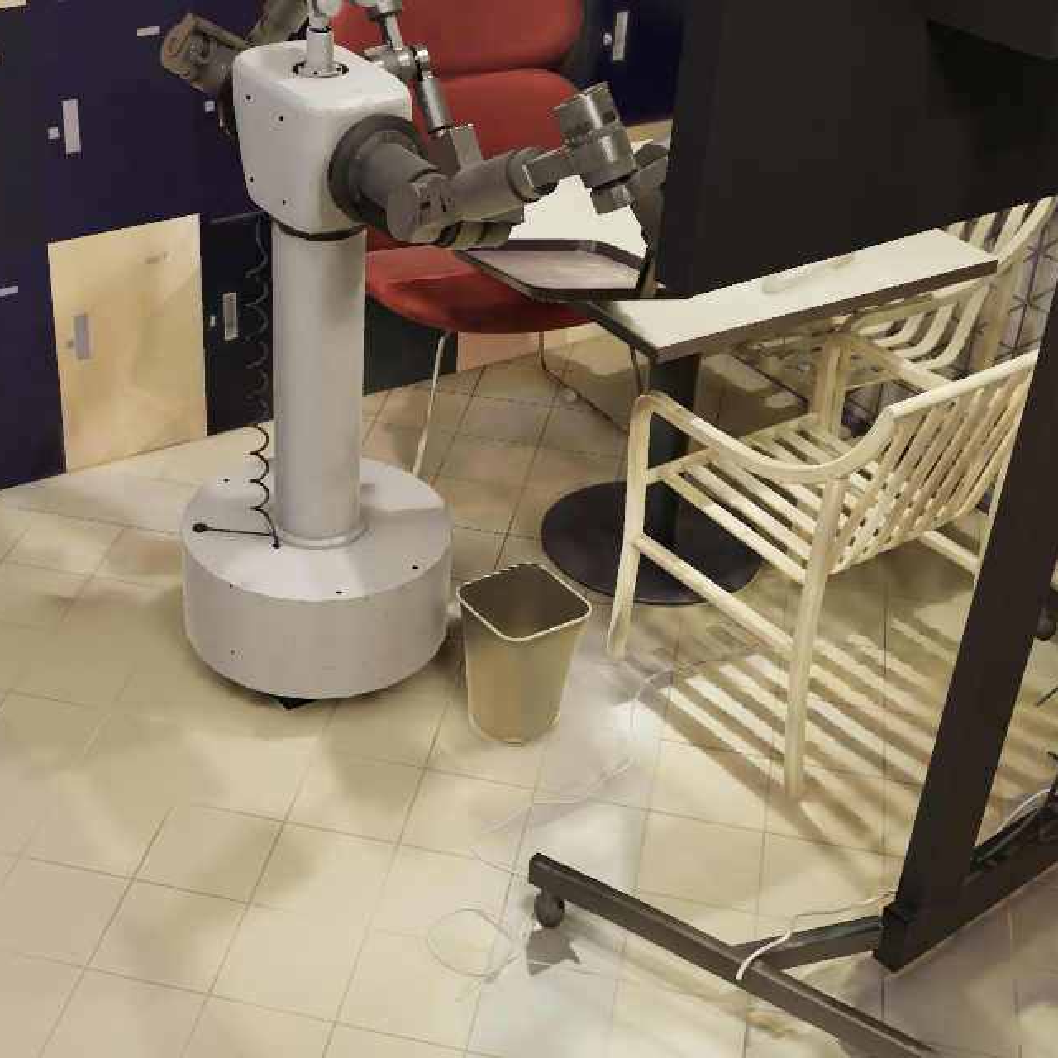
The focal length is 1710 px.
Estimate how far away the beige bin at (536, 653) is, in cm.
312.6
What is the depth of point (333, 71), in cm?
272.6
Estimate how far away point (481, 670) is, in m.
3.053
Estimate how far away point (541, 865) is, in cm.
268.4
